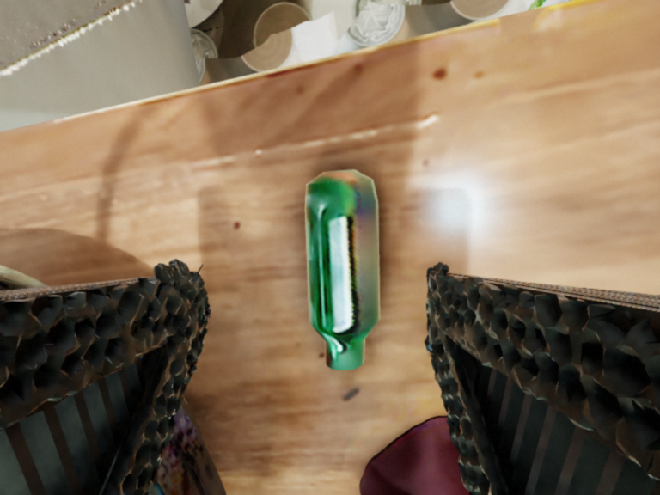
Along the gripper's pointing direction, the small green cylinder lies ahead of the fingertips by 33mm.
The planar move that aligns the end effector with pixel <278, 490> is 21mm to the left and 124mm down.
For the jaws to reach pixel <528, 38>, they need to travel 71mm to the right, 66mm up and 60mm forward.
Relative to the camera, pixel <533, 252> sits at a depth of 134mm.
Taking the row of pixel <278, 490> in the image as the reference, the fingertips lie above it.
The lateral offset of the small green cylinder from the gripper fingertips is 10mm to the right.
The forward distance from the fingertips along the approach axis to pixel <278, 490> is 39mm.
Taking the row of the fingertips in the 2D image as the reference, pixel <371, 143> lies above it.
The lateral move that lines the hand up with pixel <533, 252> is 79mm to the right.
